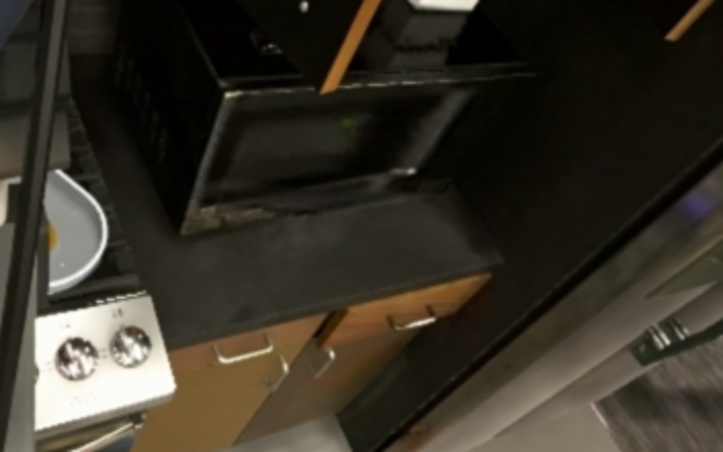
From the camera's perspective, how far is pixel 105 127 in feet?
3.67

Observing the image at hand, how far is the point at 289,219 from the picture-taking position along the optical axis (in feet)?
3.73

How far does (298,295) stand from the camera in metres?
1.07

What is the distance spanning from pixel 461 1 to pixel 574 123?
0.27m

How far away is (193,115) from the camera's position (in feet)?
2.95

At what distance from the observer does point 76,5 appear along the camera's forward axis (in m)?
1.12

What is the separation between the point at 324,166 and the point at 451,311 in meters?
0.52

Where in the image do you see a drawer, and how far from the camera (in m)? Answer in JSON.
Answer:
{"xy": [420, 301], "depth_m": 1.283}

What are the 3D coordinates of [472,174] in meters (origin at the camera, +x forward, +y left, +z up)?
(1.361, -0.202, 0.095)

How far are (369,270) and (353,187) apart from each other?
14.6cm

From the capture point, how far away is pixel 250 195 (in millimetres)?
1020

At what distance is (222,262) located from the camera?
104.7 centimetres

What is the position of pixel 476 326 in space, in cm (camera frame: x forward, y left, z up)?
(140.6, -22.1, -20.7)

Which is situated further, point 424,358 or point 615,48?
point 424,358

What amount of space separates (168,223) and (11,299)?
0.95 meters

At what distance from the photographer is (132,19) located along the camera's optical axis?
103.2cm
